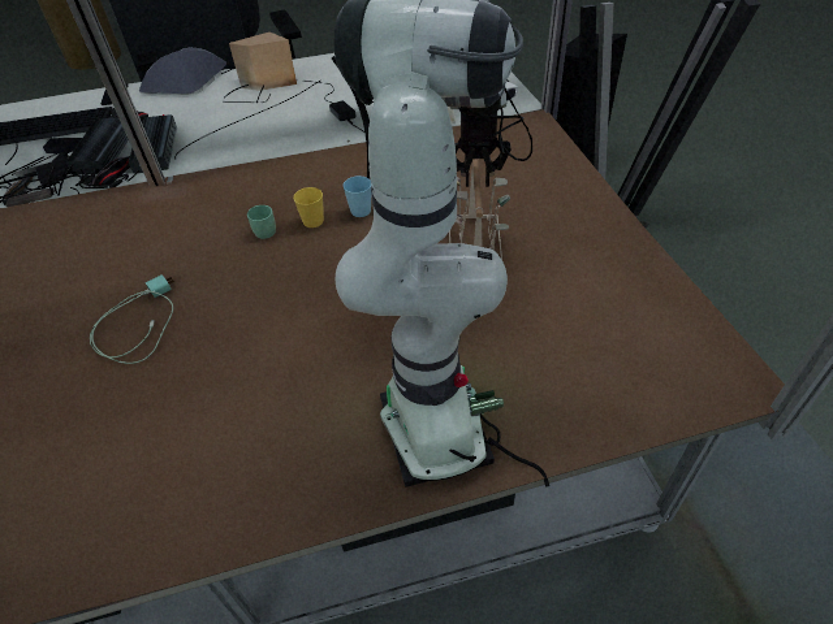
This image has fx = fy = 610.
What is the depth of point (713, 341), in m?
1.27
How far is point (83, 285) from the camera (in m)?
1.48
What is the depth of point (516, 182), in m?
1.68
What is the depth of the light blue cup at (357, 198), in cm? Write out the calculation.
True span: about 10.7 cm
Opposite edges: (357, 175), (357, 217)
Span in the image = 217 - 175 = 42 px
Distance from the camera = focal length * true span / span in the image = 610 * 10.7 / 42 = 155.4 cm
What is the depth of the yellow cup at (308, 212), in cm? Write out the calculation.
True span: about 10.3 cm
Opposite edges: (307, 187), (310, 227)
Span in the image = sqrt((310 - 307)^2 + (227 - 187)^2) = 40 px
Distance from the camera = focal length * true span / span in the image = 610 * 10.3 / 40 = 157.1 cm
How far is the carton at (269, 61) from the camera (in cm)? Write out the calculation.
True span: about 20.1 cm
Opposite edges: (235, 70), (291, 56)
Span in the image = sqrt((291 - 235)^2 + (70 - 56)^2) = 58 px
Distance from the camera = focal length * true span / span in the image = 610 * 20.1 / 58 = 211.4 cm
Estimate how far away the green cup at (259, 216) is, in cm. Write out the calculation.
True span: about 8.8 cm
Opposite edges: (257, 205), (265, 237)
Span in the image = sqrt((265 - 257)^2 + (237 - 205)^2) = 33 px
Distance from the camera = focal length * true span / span in the image = 610 * 8.8 / 33 = 162.7 cm
